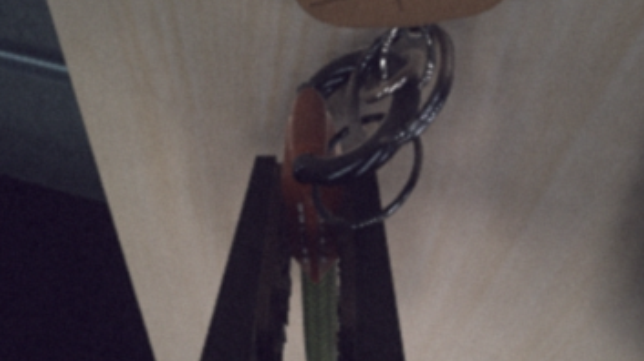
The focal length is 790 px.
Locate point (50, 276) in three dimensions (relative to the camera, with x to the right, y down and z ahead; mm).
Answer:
(-566, 199, 1664)

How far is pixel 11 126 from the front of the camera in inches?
70.47

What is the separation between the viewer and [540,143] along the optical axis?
0.495 ft

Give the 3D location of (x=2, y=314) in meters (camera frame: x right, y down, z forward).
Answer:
(-0.646, 0.271, 1.623)

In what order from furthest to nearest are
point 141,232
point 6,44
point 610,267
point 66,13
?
point 6,44 → point 141,232 → point 610,267 → point 66,13

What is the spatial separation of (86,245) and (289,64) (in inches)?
64.35

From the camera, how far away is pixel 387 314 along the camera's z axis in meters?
0.122

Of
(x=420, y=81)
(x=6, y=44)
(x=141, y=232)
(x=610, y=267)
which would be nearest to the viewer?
(x=420, y=81)

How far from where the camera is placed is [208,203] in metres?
0.207

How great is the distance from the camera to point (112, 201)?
0.726 feet

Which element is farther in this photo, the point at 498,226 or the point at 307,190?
the point at 498,226

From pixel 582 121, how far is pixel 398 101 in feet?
0.126

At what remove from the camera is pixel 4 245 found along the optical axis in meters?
1.702

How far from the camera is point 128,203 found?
0.720 feet

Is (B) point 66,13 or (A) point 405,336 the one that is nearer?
(B) point 66,13

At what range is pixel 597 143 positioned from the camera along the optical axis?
146 mm

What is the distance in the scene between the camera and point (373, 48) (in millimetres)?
136

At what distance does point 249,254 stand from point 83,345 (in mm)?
1560

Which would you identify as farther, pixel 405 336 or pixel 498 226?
pixel 405 336

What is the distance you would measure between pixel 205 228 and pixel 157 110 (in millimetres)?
51

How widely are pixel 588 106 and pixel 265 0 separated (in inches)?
2.39

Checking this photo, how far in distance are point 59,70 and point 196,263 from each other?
133.5 centimetres

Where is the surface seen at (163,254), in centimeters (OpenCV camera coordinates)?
(-4.8, 2.2, 24.1)
